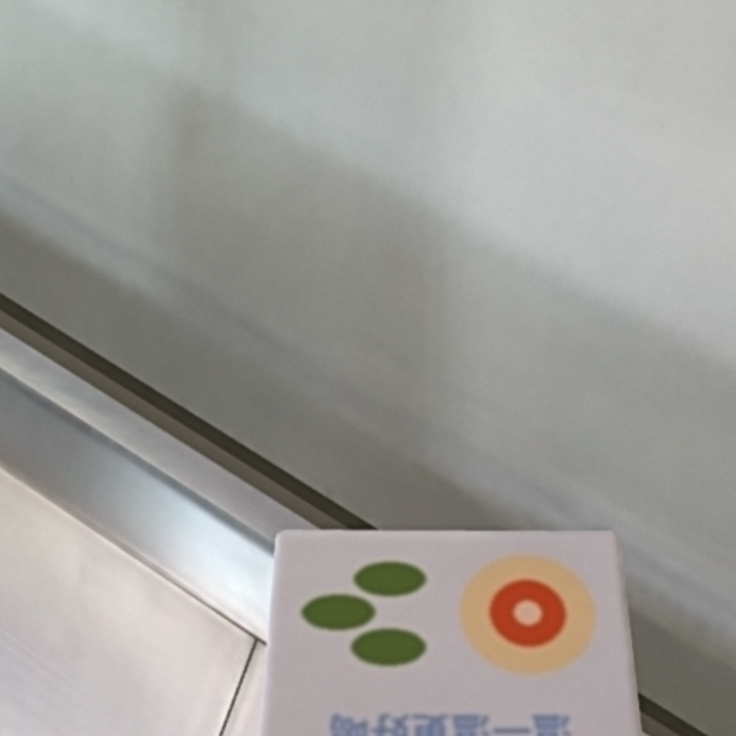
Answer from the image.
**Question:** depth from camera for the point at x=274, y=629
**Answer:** roughly 8.1 in

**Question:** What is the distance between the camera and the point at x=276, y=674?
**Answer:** roughly 7.9 in

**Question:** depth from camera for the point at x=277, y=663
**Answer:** roughly 8.0 in

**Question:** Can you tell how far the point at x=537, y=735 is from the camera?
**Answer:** roughly 7.6 in

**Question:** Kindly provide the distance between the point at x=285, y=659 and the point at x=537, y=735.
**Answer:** roughly 1.7 in

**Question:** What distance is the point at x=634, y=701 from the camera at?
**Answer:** roughly 7.7 in

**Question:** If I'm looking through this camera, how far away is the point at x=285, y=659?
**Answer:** roughly 8.0 in

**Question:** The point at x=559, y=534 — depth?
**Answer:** roughly 8.5 in

